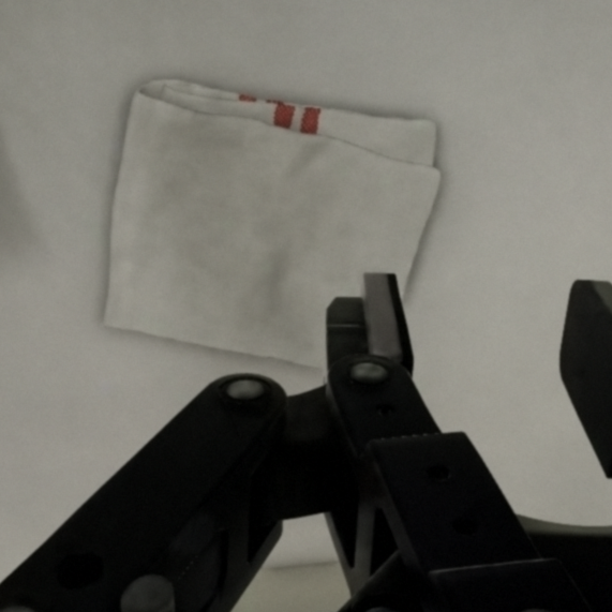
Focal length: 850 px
Depth to the spot at (21, 77), please. A rough figure will do. -> 0.43 m
Depth to the spot at (417, 71), please. A rough figure will do. -> 0.45 m
Depth to the spot at (230, 443), please. A rough figure will do. -> 0.11 m
Depth to the spot at (222, 63), please. A rough figure will do. -> 0.44 m
Depth to the spot at (237, 270), please. A rough figure will do. -> 0.48 m
Depth to the spot at (237, 29), please. A rough figure will do. -> 0.43 m
What depth does the camera see the spot at (491, 435) at? A rough figure will do. -> 0.57 m
